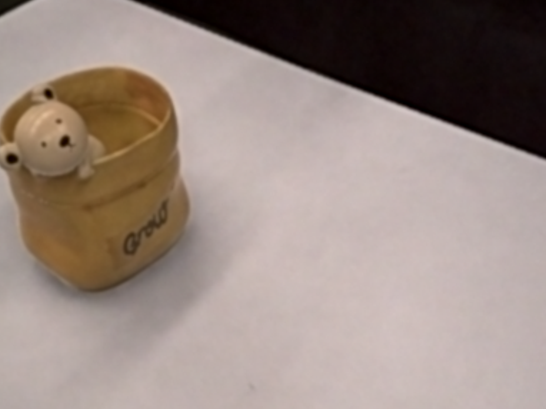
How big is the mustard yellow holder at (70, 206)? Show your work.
True size ≈ 10.1 cm
Edge pixels: (67, 74), (130, 278)
Size in pixels = sqrt((130 - 67)^2 + (278 - 74)^2) = 214 px
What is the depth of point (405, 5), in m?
1.332
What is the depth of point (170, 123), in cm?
24.9
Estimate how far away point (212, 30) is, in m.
1.744
